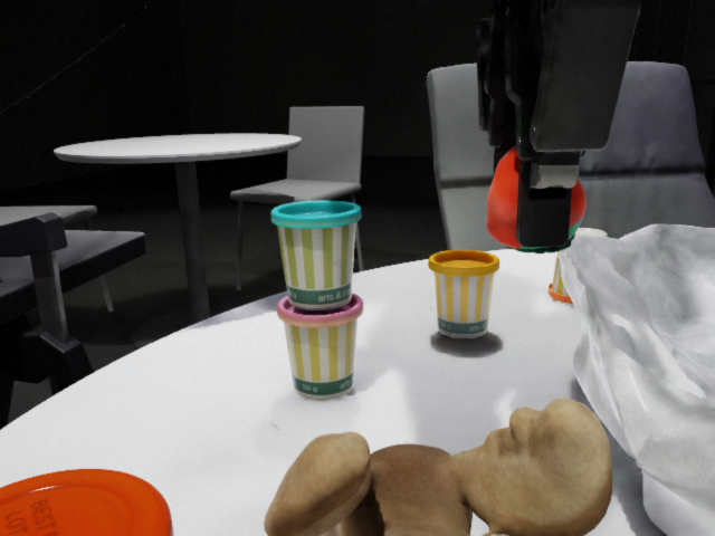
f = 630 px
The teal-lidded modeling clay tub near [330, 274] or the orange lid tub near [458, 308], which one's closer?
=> The teal-lidded modeling clay tub, it seems.
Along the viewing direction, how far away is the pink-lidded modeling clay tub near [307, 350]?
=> It's roughly 363 mm from the lens.
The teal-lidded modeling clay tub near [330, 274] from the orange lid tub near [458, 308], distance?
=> I get 134 mm.
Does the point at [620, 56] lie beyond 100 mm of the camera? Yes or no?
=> Yes.
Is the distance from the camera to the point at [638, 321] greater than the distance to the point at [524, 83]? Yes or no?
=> Yes.
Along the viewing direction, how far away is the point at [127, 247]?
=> Somewhere near 577 mm.
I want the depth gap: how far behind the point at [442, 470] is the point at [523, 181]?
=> It's 53 mm farther away.
